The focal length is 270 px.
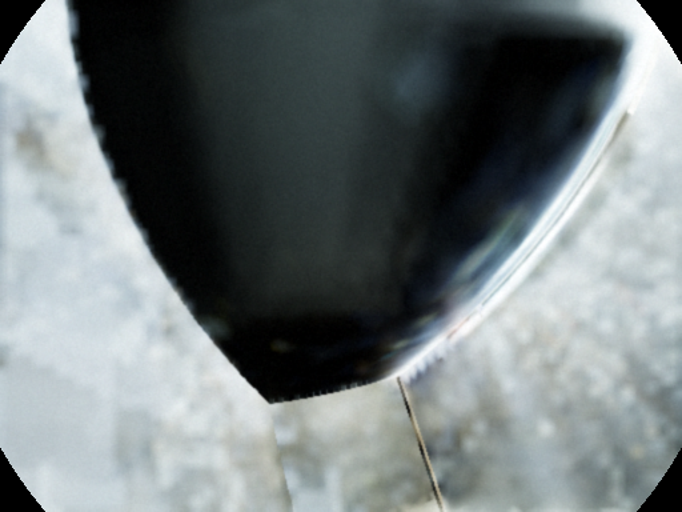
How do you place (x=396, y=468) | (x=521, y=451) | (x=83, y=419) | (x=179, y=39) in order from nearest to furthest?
(x=83, y=419) < (x=179, y=39) < (x=521, y=451) < (x=396, y=468)

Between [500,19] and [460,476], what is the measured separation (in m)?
1.43

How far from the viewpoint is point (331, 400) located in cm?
131.6

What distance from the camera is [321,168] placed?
25.3 centimetres

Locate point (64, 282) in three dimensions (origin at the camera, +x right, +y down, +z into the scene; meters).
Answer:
(-0.190, 0.018, 0.114)

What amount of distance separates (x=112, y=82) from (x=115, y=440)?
27.7 cm

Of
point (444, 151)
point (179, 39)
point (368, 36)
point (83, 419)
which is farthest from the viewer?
point (444, 151)

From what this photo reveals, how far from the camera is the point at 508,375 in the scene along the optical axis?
64.0 cm

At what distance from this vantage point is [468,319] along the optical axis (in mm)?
828

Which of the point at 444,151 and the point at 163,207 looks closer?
the point at 163,207

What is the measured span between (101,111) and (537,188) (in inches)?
22.76

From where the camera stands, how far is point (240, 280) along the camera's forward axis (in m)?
0.36

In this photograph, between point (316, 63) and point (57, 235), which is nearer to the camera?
point (57, 235)

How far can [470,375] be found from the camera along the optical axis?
81.6 centimetres

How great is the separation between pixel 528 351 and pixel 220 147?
791mm

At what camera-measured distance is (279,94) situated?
183 millimetres

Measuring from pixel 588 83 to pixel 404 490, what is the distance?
1680 mm

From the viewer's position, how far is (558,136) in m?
0.28

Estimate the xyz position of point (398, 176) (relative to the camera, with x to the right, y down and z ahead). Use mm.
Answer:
(64, -88, 285)

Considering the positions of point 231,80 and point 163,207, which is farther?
point 163,207

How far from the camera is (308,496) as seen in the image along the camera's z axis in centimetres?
96.1

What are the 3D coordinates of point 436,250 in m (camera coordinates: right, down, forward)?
(0.158, -0.010, 0.428)

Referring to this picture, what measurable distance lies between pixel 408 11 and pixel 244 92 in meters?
0.15
